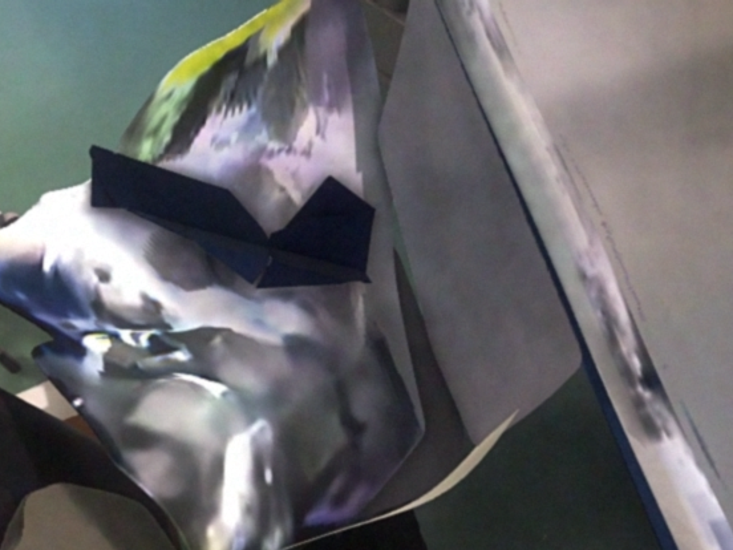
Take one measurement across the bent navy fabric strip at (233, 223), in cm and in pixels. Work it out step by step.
Actual span: about 24.5 cm
Endpoints: (90, 205), (370, 241)
Span in the image = sqrt((370 - 90)^2 + (241 - 205)^2) = 282 px
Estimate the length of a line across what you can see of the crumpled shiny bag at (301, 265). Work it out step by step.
Actual span: about 42.9 cm
Endpoints: (156, 86), (468, 471)
Span in the image = sqrt((468 - 156)^2 + (471 - 86)^2) = 496 px
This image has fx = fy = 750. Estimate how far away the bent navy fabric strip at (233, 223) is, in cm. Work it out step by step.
Distance = focal length * actual span / span in the image = 750 * 24.5 / 282 = 65.2 cm
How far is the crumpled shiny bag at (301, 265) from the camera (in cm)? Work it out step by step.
Distance = focal length * actual span / span in the image = 750 * 42.9 / 496 = 64.9 cm
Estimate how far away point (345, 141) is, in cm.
67.8
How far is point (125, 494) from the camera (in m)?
0.81
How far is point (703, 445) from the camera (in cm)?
40.8
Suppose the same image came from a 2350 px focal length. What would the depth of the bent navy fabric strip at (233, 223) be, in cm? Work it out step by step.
Distance = focal length * actual span / span in the image = 2350 * 24.5 / 282 = 204.2 cm
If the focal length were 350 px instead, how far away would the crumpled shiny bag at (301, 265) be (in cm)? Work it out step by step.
Distance = focal length * actual span / span in the image = 350 * 42.9 / 496 = 30.3 cm
